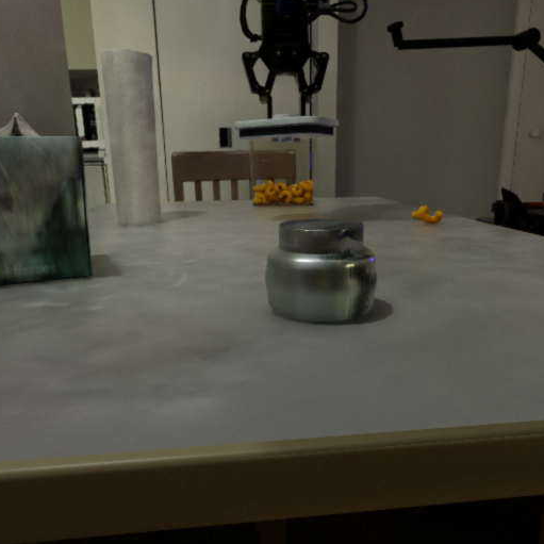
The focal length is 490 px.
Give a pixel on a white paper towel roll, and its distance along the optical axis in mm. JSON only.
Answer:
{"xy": [126, 88], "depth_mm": 804}

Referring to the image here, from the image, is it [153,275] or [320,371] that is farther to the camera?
[153,275]

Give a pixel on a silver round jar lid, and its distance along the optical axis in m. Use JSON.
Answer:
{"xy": [300, 234], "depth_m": 0.329}

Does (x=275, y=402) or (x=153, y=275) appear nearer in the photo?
(x=275, y=402)

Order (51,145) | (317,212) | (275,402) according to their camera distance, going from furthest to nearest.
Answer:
(317,212), (51,145), (275,402)

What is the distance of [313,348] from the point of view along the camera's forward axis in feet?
0.937

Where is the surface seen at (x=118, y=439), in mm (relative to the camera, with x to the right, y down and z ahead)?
(-62, 68, 195)

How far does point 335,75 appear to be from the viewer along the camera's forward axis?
261.0cm

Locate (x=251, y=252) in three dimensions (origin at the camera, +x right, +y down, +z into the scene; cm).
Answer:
(-2.4, -2.3, 58.6)

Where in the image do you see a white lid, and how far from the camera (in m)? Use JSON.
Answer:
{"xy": [307, 127], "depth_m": 0.751}

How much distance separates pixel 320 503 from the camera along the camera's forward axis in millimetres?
191

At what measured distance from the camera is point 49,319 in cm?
34.7

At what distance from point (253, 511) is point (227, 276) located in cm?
29.8

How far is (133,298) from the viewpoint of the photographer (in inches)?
15.67

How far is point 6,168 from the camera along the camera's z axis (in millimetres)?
429

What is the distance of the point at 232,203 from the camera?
1243mm

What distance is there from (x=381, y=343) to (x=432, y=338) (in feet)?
0.112

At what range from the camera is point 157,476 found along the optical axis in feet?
0.592

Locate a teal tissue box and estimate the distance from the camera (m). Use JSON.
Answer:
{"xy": [17, 191], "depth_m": 0.435}

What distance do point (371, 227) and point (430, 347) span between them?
20.40 inches

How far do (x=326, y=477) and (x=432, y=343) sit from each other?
0.132 metres
